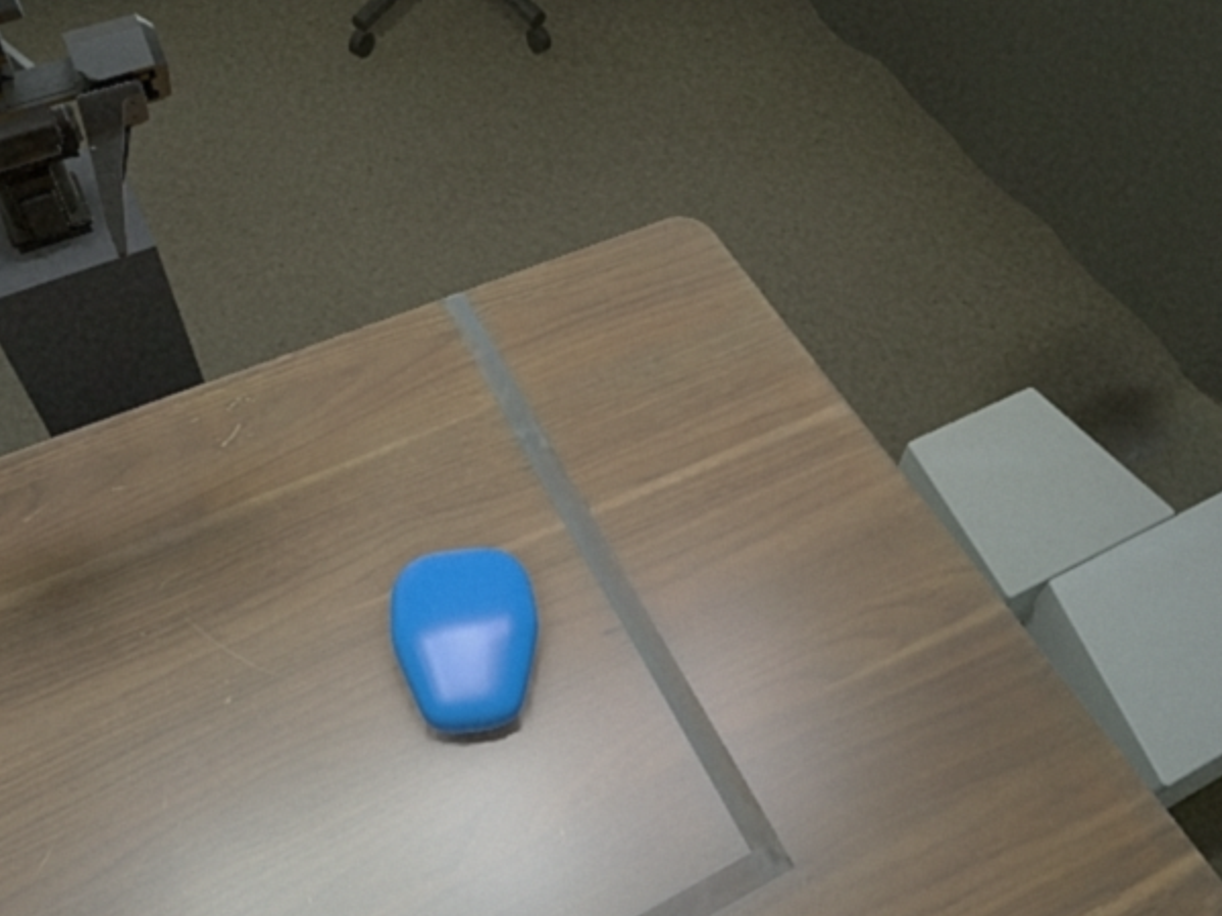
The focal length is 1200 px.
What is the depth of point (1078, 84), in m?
2.019
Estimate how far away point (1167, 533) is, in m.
1.460
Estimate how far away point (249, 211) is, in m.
2.207
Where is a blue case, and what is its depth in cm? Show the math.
Position in the image: (474, 627)
Edges: (464, 549), (464, 732)
Size in the image = 732 - 549 = 183 px
True size ≈ 11.4 cm
Distance from the camera = focal length · true size / size in the image = 1200 · 11.4 / 183 = 74.8 cm
